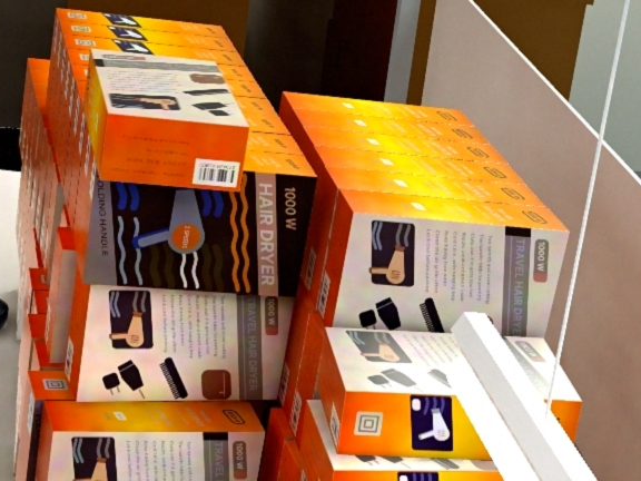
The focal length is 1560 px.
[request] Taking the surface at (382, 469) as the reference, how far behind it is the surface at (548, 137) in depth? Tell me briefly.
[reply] Close to 0.68 m.
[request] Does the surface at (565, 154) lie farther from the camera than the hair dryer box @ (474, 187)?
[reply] yes
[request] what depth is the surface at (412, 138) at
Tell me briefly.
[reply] 1.46 m.
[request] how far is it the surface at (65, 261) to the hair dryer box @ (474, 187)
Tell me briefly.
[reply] About 0.36 m apart.
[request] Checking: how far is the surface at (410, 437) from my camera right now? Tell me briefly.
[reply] Estimated at 1.19 m.
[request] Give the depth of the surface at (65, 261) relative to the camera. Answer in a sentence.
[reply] I'd estimate 1.37 m.
